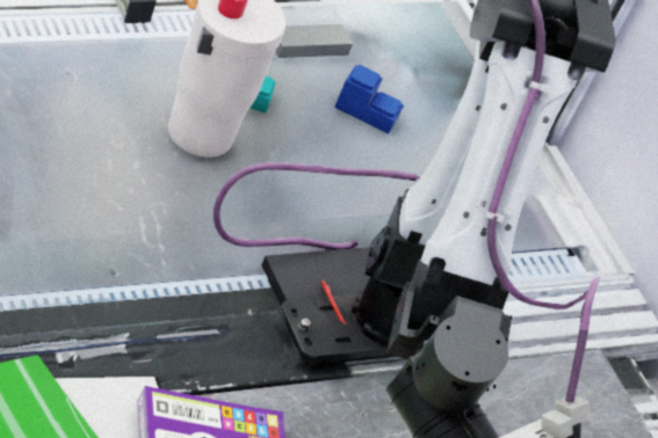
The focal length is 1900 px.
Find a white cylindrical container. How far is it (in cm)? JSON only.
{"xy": [214, 82], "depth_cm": 181.9}
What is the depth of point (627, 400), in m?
1.824
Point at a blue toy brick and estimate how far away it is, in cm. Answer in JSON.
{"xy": [370, 106], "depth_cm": 198.1}
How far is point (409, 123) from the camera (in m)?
2.008
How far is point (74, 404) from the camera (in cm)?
165.5
